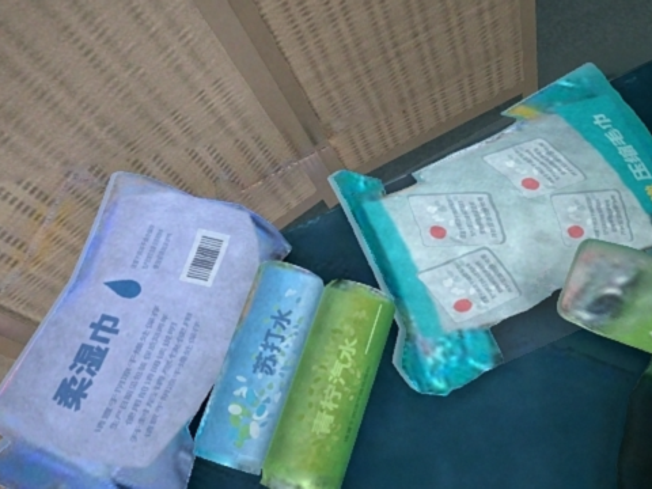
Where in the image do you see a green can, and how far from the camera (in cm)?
[348,326], 43.5 cm

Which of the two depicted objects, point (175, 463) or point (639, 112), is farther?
point (639, 112)

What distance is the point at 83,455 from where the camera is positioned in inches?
17.66

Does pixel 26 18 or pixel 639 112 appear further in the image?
pixel 26 18

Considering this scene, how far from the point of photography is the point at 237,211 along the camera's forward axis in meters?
0.528

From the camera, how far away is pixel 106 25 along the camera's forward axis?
84.6 cm

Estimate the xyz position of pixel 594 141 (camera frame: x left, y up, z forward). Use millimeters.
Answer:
(-198, 76, 470)

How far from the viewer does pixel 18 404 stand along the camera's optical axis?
1.538 feet

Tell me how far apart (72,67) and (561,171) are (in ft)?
2.200

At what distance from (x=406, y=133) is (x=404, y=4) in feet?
1.063

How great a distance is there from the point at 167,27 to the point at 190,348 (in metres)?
0.586

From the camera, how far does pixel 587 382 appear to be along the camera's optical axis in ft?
1.389

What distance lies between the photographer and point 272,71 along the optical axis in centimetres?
104.2

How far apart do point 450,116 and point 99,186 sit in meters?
0.690

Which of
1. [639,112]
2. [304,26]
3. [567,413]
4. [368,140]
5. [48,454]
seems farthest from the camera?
[368,140]

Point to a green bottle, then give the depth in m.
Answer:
(607, 288), 0.367 m

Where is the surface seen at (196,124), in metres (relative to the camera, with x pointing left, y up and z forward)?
(0.207, 0.193, 1.046)

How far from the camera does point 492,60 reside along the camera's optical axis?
1.216 metres

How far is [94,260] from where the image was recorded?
49.4 cm
